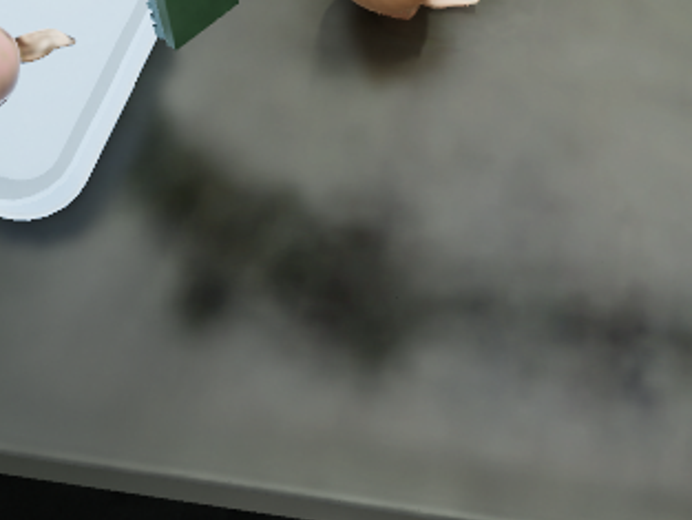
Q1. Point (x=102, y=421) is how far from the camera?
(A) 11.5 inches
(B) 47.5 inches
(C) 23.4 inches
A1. A

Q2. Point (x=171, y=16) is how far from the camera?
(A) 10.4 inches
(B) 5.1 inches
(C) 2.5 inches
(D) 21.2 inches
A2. A

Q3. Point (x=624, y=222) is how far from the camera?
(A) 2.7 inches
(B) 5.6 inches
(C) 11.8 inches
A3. C

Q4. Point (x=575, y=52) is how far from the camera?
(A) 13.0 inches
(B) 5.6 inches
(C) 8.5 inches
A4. A

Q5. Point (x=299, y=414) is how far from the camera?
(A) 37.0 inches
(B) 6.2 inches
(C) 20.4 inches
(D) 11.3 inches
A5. D

